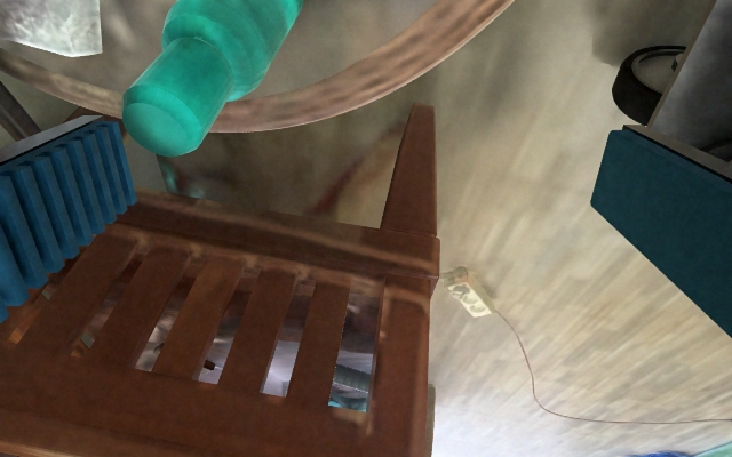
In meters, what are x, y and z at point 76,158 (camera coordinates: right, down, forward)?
(-0.046, -0.011, 0.070)

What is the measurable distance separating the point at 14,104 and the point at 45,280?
34.0 cm

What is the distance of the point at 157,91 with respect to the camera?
144mm

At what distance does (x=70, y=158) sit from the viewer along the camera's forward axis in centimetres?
7.0

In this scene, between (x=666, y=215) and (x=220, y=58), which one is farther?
(x=220, y=58)

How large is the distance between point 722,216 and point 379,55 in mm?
224

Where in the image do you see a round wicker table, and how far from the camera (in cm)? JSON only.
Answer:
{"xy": [386, 63], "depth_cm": 25.7}

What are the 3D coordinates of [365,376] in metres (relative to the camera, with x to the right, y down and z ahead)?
(-0.001, 0.208, 0.626)

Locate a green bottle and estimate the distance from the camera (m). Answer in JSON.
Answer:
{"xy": [215, 42], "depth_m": 0.172}

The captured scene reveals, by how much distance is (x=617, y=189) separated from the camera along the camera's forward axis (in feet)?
0.265

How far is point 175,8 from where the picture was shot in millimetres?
176

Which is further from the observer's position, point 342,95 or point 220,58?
point 342,95

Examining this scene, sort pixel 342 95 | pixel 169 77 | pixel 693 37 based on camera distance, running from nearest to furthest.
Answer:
pixel 169 77 → pixel 342 95 → pixel 693 37

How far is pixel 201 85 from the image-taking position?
0.157m

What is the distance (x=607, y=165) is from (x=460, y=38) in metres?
0.184

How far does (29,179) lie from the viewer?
0.198ft

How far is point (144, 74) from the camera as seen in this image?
0.494ft

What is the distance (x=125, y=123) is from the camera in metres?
0.150

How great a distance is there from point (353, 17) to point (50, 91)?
22.9 centimetres
